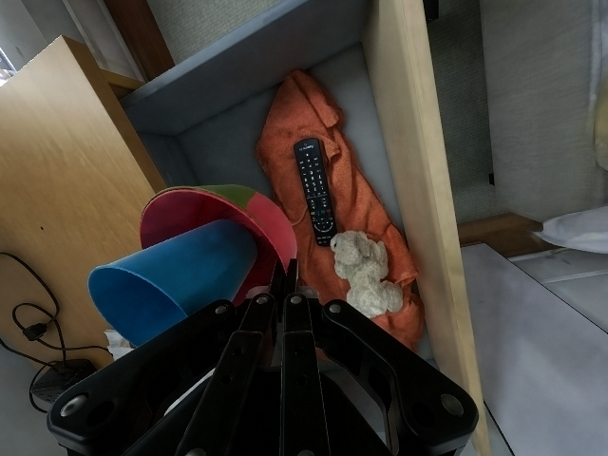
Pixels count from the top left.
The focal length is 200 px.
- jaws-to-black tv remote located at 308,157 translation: right by 2 centimeters, up by 6 centimeters, forward by 27 centimeters
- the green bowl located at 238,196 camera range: 13 centimeters
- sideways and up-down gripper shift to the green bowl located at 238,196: left by 3 centimeters, up by 5 centimeters
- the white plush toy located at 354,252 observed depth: 36 centimeters
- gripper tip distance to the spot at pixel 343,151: 29 centimeters
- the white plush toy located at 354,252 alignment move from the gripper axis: right by 10 centimeters, down by 9 centimeters
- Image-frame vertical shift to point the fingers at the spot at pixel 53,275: down
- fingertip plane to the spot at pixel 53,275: 13 centimeters
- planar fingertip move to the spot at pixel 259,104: left by 7 centimeters, up by 15 centimeters
